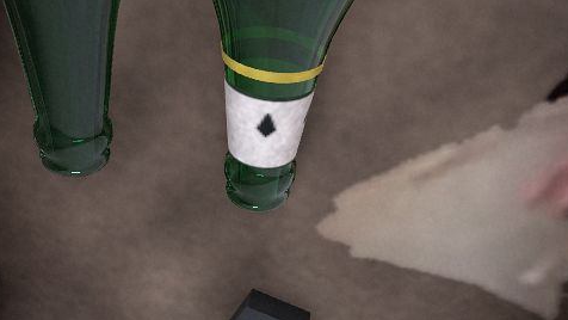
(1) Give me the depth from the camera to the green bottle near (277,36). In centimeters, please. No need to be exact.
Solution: 17
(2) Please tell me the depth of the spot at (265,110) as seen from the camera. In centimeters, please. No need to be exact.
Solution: 19
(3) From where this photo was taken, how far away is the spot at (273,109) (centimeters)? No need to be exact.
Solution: 19
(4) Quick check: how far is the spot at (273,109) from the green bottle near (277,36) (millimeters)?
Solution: 29
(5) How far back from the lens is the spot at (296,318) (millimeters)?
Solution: 308
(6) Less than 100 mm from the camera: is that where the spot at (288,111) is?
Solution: no
